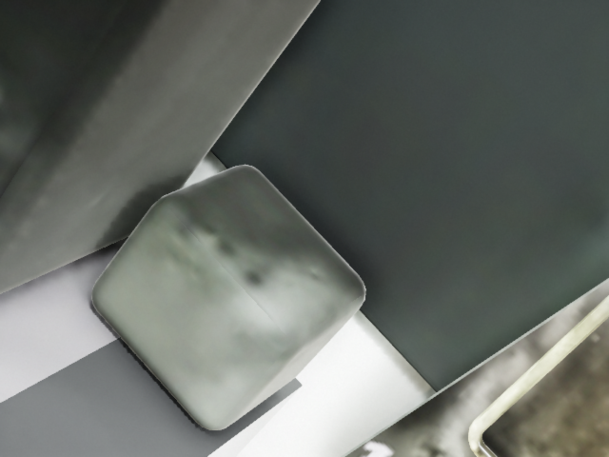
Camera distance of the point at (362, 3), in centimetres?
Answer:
The distance from the camera to the point at (362, 3) is 40.1 cm.
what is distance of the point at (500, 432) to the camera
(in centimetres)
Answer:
The point at (500, 432) appears at a camera distance of 40.1 cm.
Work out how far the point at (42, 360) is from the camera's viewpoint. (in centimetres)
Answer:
The camera sees the point at (42, 360) at a depth of 38.6 cm.
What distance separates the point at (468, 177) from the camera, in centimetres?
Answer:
The range from the camera to the point at (468, 177) is 39.9 cm.
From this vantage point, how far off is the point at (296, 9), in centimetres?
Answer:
The point at (296, 9) is at a depth of 37.8 cm.
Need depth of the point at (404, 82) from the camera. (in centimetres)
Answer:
The point at (404, 82) appears at a camera distance of 40.1 cm.
